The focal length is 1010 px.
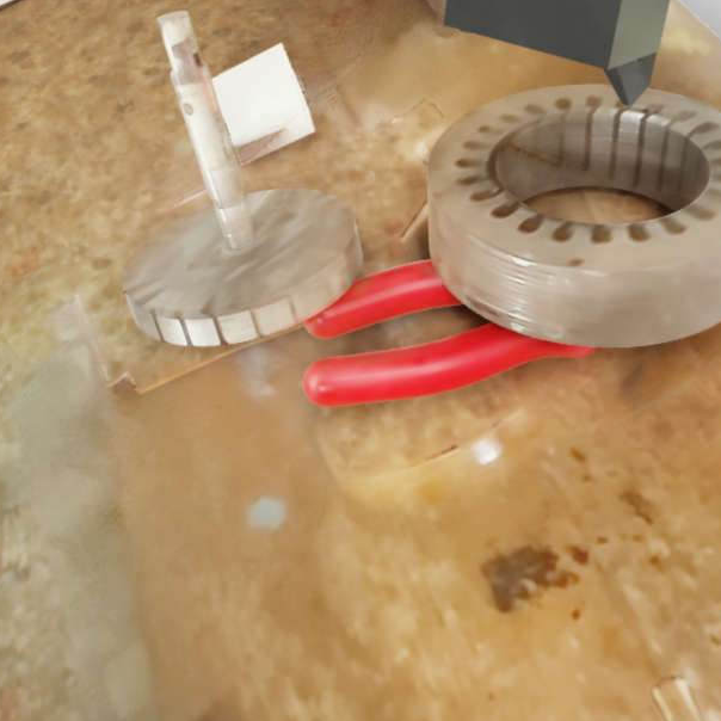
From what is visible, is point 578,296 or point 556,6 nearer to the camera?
point 556,6

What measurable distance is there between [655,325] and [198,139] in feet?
0.624

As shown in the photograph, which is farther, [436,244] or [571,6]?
[436,244]

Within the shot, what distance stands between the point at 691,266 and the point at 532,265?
5.4 cm

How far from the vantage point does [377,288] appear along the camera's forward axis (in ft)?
1.347

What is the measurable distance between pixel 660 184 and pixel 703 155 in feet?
0.114

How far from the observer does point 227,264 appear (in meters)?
0.418

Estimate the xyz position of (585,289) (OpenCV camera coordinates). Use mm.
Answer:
(78, -25, 350)

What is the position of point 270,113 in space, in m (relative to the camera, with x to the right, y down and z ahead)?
(-0.046, -0.125, 0.511)

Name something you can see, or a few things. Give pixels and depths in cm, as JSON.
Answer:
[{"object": "white rectangular block", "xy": [269, 98], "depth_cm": 52.0}, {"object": "rotor", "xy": [270, 258], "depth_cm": 41.4}, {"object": "thick stator ring", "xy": [480, 182], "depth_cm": 39.0}, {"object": "red handled pliers", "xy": [376, 377], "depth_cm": 38.4}]

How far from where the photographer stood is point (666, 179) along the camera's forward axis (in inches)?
16.70

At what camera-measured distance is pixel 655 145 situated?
420mm

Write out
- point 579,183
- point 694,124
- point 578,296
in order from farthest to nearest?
point 579,183, point 694,124, point 578,296

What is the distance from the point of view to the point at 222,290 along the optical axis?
1.314 ft

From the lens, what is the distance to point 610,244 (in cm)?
35.4

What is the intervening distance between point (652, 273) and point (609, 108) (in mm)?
113

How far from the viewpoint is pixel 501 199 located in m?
0.379

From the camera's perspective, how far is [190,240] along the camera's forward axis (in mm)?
447
